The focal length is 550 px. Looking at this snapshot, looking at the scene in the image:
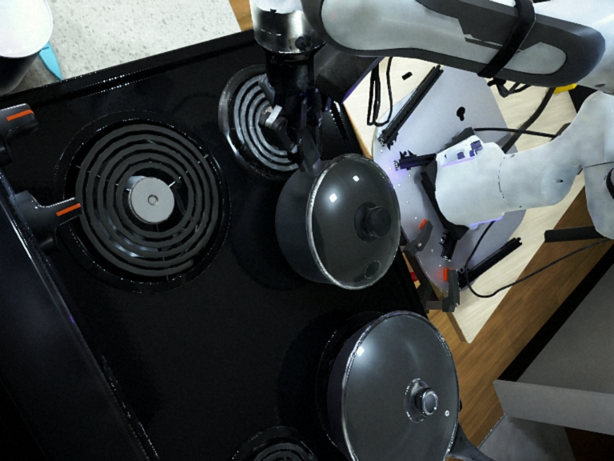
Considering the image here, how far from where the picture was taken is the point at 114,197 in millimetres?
706

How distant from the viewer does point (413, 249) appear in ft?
3.676

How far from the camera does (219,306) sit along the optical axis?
2.450 ft

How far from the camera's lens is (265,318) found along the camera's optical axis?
79.0 centimetres

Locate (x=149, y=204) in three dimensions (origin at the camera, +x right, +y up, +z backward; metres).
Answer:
(-0.198, 0.033, -0.687)

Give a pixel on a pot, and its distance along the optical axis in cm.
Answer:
[289,218], 75.7 cm

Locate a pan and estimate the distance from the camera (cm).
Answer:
[340,362], 80.2 cm

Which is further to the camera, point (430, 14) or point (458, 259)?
point (458, 259)

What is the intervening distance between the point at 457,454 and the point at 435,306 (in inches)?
14.34

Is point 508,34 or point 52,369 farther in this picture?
point 508,34

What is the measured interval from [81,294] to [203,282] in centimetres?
15.7

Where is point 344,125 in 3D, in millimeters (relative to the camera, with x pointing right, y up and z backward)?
(62, 174, -911)

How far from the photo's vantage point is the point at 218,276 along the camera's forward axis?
0.751 meters

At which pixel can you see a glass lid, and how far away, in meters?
(413, 390), 0.814 meters

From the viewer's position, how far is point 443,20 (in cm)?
43.6

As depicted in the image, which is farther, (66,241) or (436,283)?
(436,283)

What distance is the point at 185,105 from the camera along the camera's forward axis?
0.745 m

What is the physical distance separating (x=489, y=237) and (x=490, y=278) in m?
0.096

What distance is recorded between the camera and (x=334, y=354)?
2.844ft

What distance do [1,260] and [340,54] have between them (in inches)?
14.64
